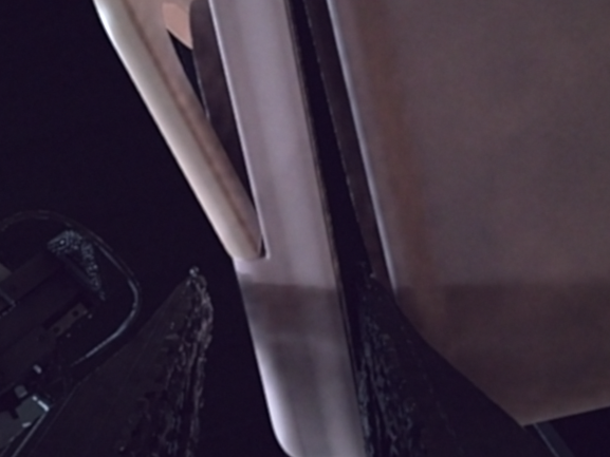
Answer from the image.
farther from camera: the point at x=447, y=79 than the point at x=17, y=233? Answer: No.
how far the point at x=447, y=79 from the point at x=34, y=228
Roughly is fine. Answer: Best guess: 5 feet.
Depth ordering question: the point at x=506, y=34 in front of the point at x=8, y=212 relative to the camera? Answer: Yes.
